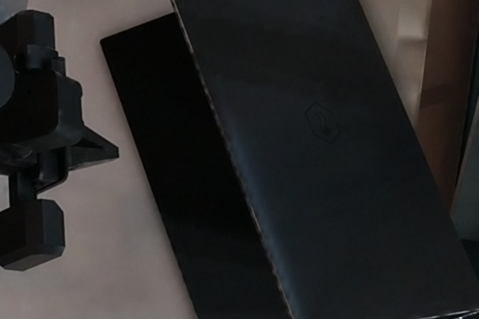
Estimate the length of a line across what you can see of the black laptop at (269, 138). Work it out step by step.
True size ≈ 24.8 cm
Endpoints: (149, 182), (398, 93)
Apparent size = √((398 − 149)² + (182 − 93)²) = 264 px
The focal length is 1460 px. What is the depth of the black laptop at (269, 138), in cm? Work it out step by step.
Distance = focal length × true size / apparent size = 1460 × 24.8 / 264 = 137.2 cm
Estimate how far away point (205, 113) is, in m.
1.403
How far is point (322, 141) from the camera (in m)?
1.274
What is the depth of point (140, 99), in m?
1.418
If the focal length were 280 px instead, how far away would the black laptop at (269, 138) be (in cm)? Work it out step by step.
Distance = focal length × true size / apparent size = 280 × 24.8 / 264 = 26.3 cm
